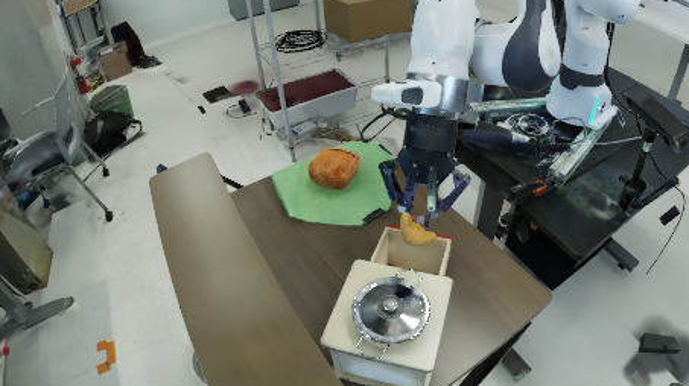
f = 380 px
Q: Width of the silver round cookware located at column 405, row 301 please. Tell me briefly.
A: Probably around 9.7 centimeters.
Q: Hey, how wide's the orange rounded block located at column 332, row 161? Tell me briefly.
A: 10.1 centimeters wide.
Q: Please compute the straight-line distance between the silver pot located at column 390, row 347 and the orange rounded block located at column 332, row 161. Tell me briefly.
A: My estimate is 47.3 centimeters.
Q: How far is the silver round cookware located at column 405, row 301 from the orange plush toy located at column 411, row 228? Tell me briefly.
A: The distance is about 11.0 centimeters.
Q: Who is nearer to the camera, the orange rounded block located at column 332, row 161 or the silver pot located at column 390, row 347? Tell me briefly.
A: The silver pot is in front.
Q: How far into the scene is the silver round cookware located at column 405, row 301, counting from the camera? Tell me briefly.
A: The depth is 47.6 centimeters.
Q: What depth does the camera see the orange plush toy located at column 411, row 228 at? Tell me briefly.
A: It's about 54.0 centimeters away.
